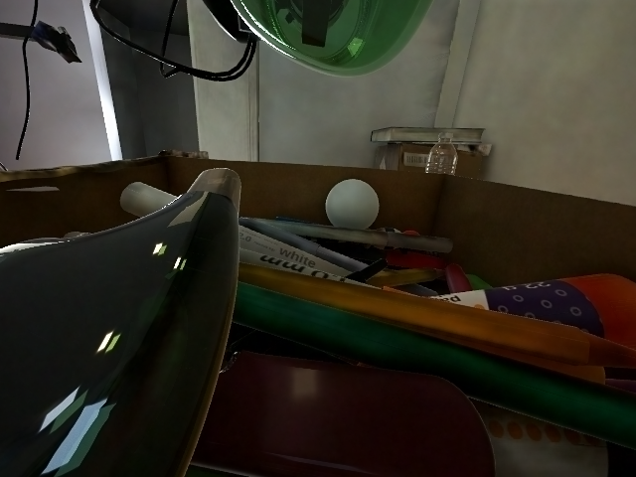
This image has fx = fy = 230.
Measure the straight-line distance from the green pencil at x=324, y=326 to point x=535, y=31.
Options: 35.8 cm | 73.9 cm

73.9 cm

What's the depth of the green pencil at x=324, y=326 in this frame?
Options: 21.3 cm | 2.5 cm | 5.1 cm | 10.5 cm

5.1 cm

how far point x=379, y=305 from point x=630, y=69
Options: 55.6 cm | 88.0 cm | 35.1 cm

55.6 cm

